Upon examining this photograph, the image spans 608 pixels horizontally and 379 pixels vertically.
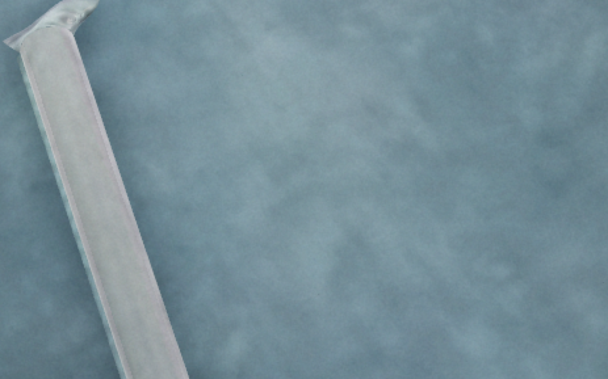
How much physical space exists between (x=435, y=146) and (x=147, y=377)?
86mm

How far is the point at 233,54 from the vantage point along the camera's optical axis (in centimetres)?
101.7

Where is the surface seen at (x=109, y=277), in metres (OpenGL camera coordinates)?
(-0.041, -0.018, -0.975)

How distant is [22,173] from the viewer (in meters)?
1.005

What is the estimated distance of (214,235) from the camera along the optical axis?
38.99 inches

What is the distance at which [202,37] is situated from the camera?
1.021m

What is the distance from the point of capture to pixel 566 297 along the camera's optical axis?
97.1cm

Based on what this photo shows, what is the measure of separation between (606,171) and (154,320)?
0.336ft

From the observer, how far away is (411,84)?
100.7 cm

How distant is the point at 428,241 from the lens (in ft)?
3.226

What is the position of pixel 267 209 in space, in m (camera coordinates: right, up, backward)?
(-0.008, -0.004, -0.993)

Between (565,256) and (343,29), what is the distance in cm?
7.9

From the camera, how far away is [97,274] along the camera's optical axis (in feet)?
3.209

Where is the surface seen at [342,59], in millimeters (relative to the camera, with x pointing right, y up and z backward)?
(8, 28, -1013)

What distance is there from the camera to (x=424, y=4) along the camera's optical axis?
1019 millimetres

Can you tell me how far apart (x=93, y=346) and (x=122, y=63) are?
7.4 cm
